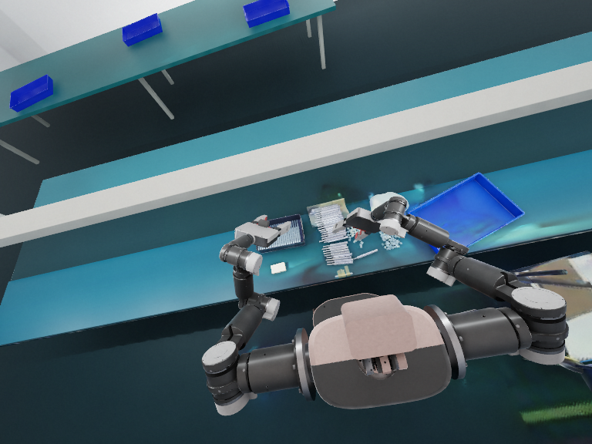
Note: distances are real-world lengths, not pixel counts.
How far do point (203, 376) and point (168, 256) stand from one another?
96.8 centimetres

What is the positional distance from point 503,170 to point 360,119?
2.814ft

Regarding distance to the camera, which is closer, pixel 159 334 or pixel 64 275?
pixel 64 275

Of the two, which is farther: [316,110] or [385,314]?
[316,110]

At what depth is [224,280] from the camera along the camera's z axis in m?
1.36

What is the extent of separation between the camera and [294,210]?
146.2cm

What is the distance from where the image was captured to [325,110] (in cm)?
172.1

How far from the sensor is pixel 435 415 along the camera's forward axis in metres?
1.47

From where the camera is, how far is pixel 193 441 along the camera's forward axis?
1643 mm

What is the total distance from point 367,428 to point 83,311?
72.36 inches

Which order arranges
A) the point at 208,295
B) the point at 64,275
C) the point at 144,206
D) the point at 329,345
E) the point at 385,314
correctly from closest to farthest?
the point at 385,314, the point at 144,206, the point at 329,345, the point at 208,295, the point at 64,275

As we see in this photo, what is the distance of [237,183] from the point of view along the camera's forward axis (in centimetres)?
49.1

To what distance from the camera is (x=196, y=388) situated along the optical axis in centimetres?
176.5

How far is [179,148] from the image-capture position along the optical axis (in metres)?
1.84

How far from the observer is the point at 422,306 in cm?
171.1

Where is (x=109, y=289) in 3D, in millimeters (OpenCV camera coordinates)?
(-1111, 403, 1470)

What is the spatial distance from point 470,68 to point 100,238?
2.71 m

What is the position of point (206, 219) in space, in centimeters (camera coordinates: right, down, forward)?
(-56.1, -1.7, 155.2)

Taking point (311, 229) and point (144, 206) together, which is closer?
point (144, 206)

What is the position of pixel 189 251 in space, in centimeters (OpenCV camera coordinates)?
(-63.9, 17.7, 147.3)

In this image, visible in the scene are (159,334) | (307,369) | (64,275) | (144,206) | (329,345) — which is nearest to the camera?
(144,206)

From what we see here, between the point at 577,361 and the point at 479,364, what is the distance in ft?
1.53

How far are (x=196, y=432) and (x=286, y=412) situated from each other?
0.64m
